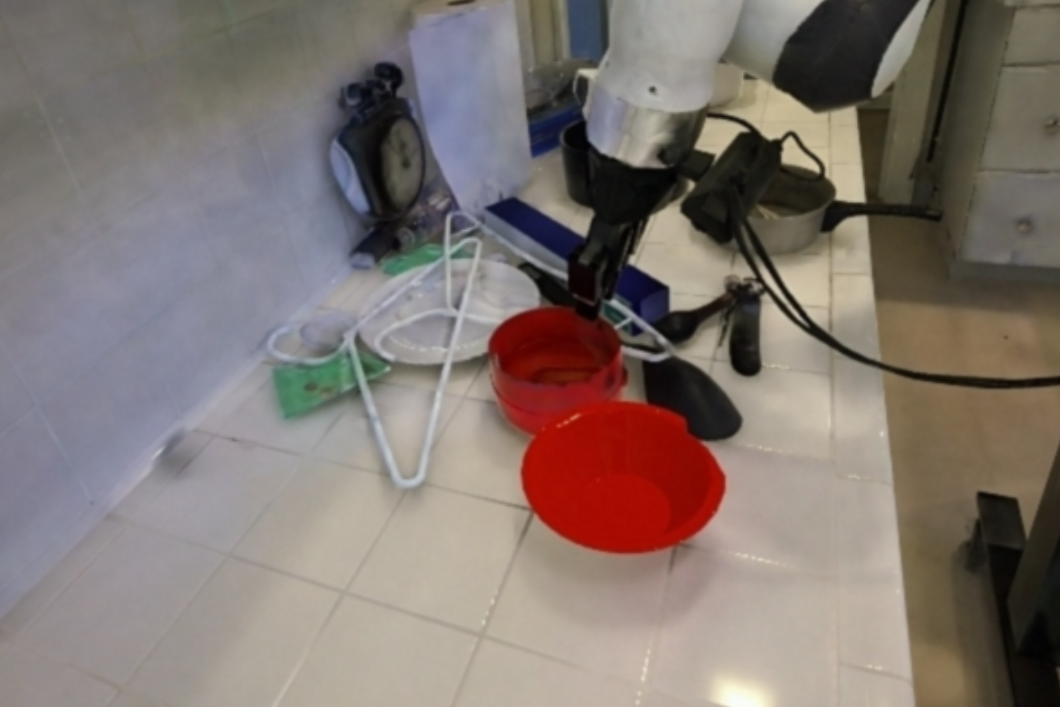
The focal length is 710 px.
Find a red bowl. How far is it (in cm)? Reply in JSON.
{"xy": [581, 358], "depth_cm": 67.3}
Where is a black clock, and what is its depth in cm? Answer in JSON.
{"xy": [366, 167], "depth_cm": 89.5}
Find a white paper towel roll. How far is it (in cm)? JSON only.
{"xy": [480, 122], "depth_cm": 101.8}
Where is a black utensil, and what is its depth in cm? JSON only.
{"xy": [746, 320], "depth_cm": 72.2}
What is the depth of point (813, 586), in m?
0.481
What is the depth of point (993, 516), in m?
1.371
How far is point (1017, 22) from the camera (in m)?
1.826
